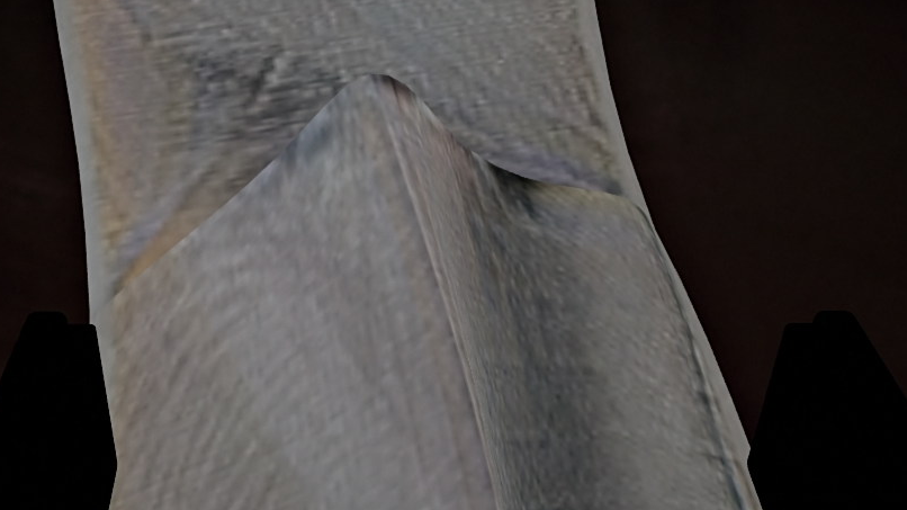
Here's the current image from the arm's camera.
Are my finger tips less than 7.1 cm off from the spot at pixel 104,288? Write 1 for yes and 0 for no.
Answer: 0
